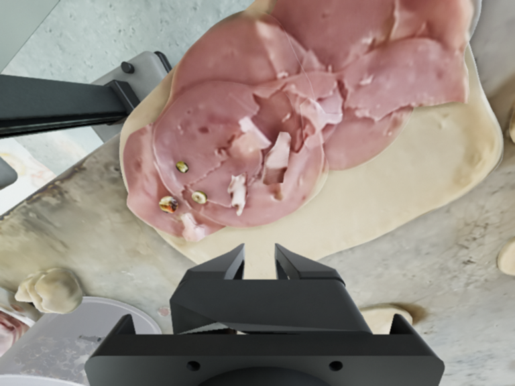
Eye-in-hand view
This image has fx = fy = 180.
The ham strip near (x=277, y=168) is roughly 21 mm across.
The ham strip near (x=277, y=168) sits 164 mm from the camera.
